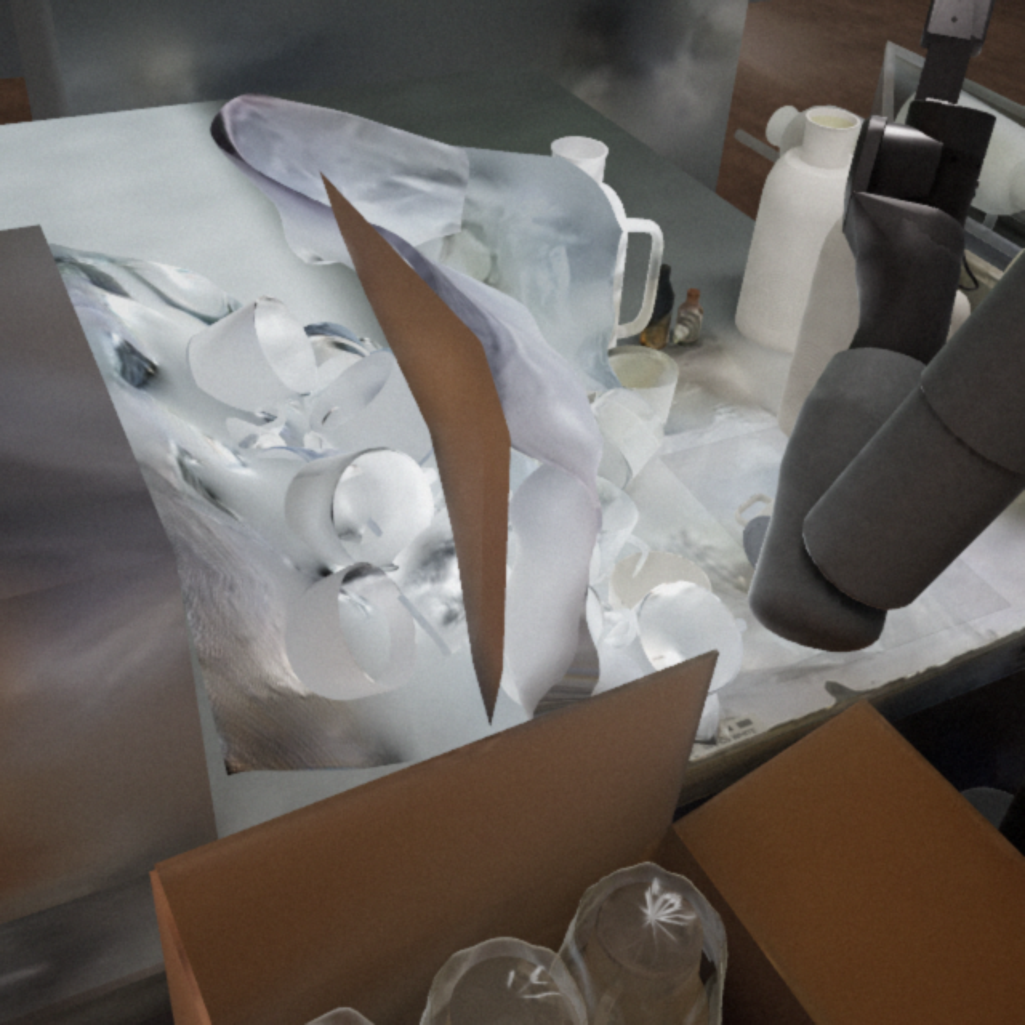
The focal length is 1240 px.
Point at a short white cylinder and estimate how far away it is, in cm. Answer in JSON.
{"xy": [396, 489], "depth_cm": 95.0}
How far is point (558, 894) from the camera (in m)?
0.98
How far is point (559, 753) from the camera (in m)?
0.85
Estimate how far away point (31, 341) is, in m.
0.94
